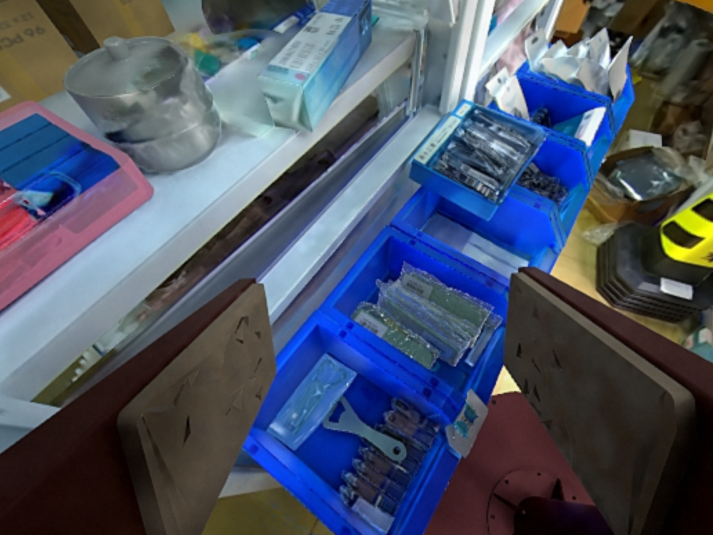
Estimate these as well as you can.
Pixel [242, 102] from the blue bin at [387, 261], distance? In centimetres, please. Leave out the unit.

21.7

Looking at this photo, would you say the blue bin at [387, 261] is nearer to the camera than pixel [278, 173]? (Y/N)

N

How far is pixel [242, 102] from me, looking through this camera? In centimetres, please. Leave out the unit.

29.2

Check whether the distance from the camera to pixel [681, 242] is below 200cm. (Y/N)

Y

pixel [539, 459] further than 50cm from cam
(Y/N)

Y

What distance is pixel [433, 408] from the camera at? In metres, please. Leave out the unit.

0.270

